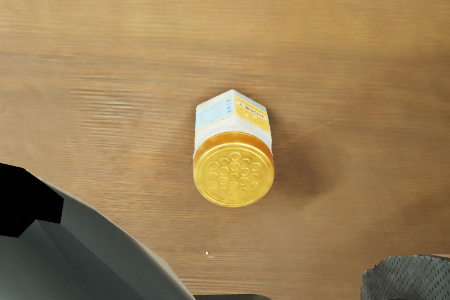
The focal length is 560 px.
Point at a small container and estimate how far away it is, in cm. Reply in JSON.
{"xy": [236, 107], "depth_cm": 28.2}
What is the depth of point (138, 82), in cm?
30.0
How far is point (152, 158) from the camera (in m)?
0.324
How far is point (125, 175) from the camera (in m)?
0.330
